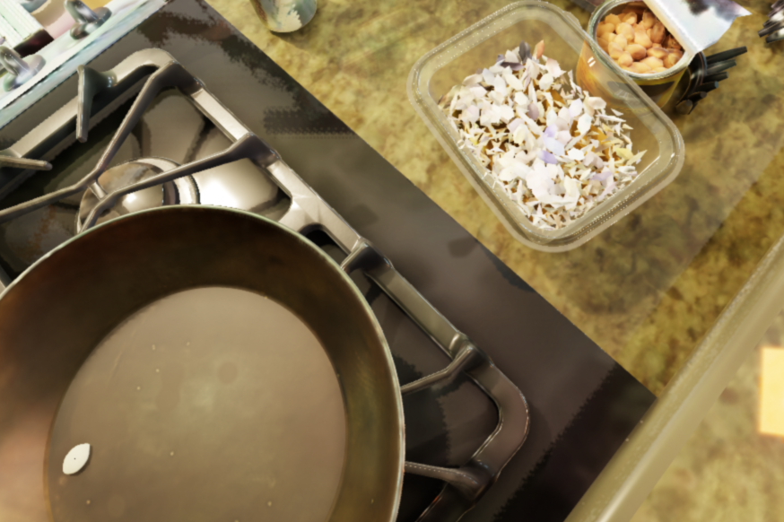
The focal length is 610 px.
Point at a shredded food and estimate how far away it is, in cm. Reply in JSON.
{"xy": [515, 141], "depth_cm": 46.1}
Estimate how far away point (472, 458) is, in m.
0.390
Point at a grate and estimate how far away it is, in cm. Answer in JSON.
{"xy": [312, 211], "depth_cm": 46.7}
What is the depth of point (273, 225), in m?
0.270
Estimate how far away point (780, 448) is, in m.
0.258
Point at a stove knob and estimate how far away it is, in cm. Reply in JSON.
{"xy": [82, 19], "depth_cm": 59.7}
